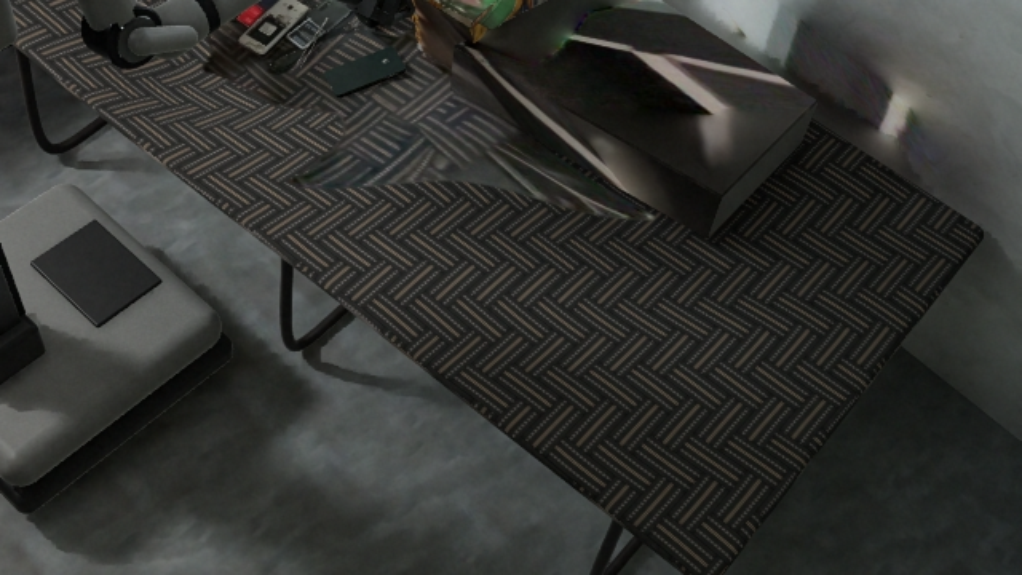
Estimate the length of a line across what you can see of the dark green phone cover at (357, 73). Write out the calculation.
True span ~ 14.4 cm
Edge pixels: (329, 84), (399, 57)
Span in pixels = sqrt((399 - 329)**2 + (84 - 57)**2) = 75 px
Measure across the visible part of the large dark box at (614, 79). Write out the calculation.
True span ~ 55.4 cm
Edge pixels: (510, 19), (772, 171)
Span in pixels = sqrt((772 - 510)**2 + (171 - 19)**2) = 303 px
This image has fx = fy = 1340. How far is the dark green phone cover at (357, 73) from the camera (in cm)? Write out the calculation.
Depth = focal length * true span / span in pixels = 1340 * 14.4 / 75 = 257.3 cm
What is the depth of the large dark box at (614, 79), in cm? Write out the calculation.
Depth = focal length * true span / span in pixels = 1340 * 55.4 / 303 = 245.0 cm
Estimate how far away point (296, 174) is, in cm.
241.0
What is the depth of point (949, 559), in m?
2.553
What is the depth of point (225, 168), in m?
2.398
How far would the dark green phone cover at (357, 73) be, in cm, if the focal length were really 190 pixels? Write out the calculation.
Depth = focal length * true span / span in pixels = 190 * 14.4 / 75 = 36.5 cm
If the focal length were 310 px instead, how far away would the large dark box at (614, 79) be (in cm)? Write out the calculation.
Depth = focal length * true span / span in pixels = 310 * 55.4 / 303 = 56.7 cm
